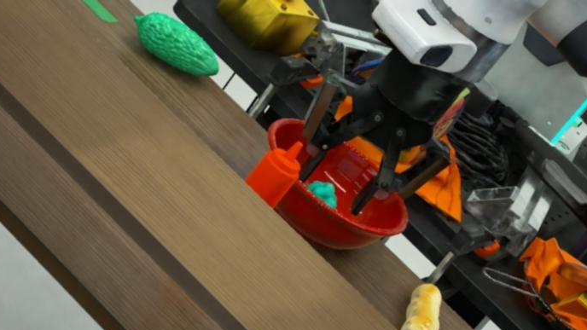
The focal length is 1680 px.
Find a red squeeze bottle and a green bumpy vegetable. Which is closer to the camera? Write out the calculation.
Red squeeze bottle: at (270, 188), depth ≈ 143.9 cm
Green bumpy vegetable: at (192, 60), depth ≈ 166.9 cm
Depths: 143.9 < 166.9
Closer: red squeeze bottle
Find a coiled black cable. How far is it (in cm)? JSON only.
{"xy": [480, 136], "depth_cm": 187.7}
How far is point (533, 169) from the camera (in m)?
1.88
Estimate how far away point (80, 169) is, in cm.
115.5
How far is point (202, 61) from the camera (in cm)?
167.4
